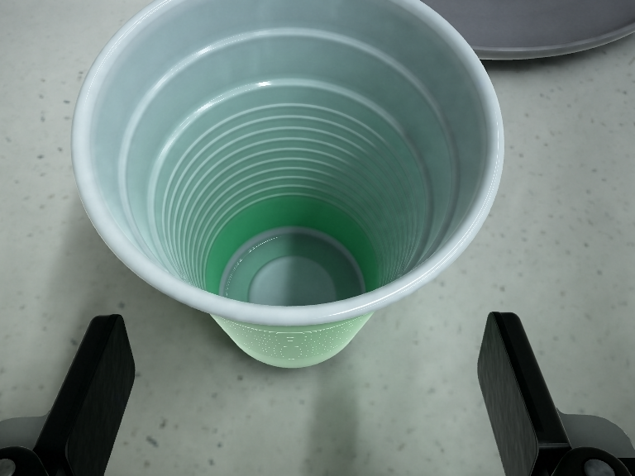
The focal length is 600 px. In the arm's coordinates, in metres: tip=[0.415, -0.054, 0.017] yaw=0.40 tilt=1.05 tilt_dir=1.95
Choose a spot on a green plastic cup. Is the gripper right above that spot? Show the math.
Green plastic cup: pixel (273, 105)
Where the gripper would land: (302, 364)
Gap right in the image ≈ -0.010 m
Gap up in the image ≈ 0.062 m
Image right, in the arm's axes = (cos(yaw), sin(yaw)) = (cos(0.40), sin(0.40)) = (0.921, 0.389)
Image up, in the arm's axes = (-sin(yaw), cos(yaw)) = (-0.389, 0.921)
Move = gap right × image right + gap up × image up = -0.010 × (0.921, 0.389) + 0.062 × (-0.389, 0.921) = (-0.033, 0.053) m
New position = tip + move = (0.415, -0.054) + (-0.033, 0.053) = (0.382, -0.001) m
Distance to move = √((-0.033)² + 0.053²) = 0.062 m
Lined up (within 0.02 m)? 0.062 ≥ 0.02, so no
